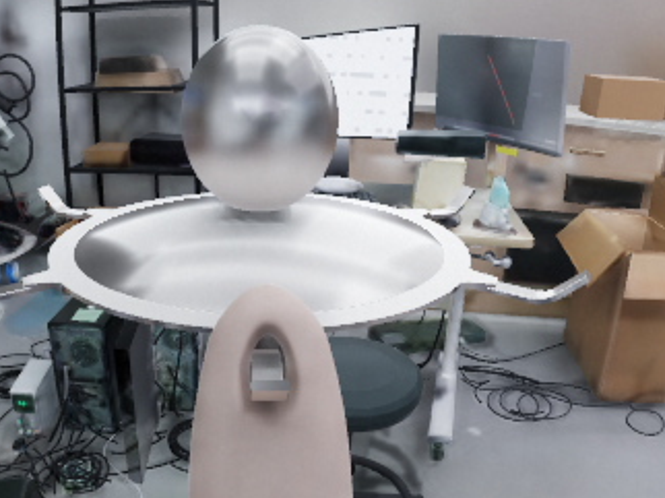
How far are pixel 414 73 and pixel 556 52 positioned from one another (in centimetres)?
42.8

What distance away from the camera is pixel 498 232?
1.558m

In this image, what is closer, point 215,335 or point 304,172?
point 215,335

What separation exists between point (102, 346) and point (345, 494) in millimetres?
1623

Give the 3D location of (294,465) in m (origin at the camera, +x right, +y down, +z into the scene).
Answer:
(-0.004, 0.028, 0.077)

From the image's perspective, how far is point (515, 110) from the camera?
184.2cm

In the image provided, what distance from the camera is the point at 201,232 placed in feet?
0.387

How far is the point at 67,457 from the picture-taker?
150.3cm

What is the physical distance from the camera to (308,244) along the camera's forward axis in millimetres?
115

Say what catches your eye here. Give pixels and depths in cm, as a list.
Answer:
- steel utensil stand [151,275]: 10.4 cm
- black stool [391,395]: 115.9 cm

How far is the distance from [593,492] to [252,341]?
1.738 m

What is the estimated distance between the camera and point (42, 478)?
4.752ft

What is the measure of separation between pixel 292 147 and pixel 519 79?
1.853 m

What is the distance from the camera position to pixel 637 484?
1.547 m

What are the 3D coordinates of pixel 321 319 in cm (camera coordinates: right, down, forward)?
(-0.2, 1.1, 9.6)

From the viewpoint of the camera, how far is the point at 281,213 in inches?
5.08

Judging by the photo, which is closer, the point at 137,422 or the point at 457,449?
the point at 137,422
